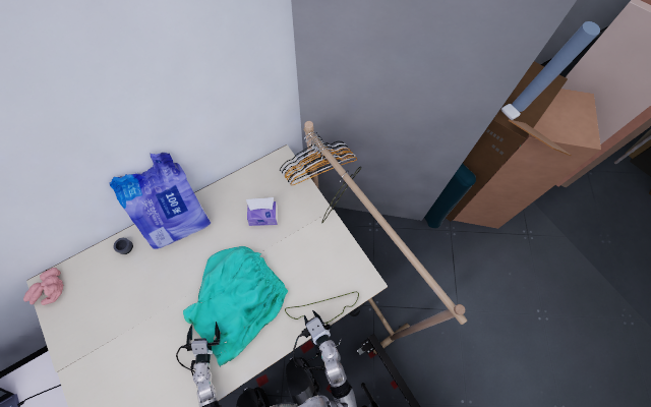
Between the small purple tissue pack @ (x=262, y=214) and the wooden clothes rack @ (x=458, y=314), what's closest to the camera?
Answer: The wooden clothes rack
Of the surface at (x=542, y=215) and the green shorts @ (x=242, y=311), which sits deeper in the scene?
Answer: The surface at (x=542, y=215)
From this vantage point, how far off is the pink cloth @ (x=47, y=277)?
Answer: 1.42 metres
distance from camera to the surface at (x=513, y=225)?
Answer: 2.42 metres
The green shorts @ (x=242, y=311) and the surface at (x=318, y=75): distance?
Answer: 0.94 metres
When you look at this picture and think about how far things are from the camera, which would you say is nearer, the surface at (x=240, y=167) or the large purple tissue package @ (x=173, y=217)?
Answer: The large purple tissue package @ (x=173, y=217)
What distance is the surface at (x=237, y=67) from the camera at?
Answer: 1.19 metres
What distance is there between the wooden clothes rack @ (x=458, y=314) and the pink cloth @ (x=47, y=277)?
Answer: 1.52 metres
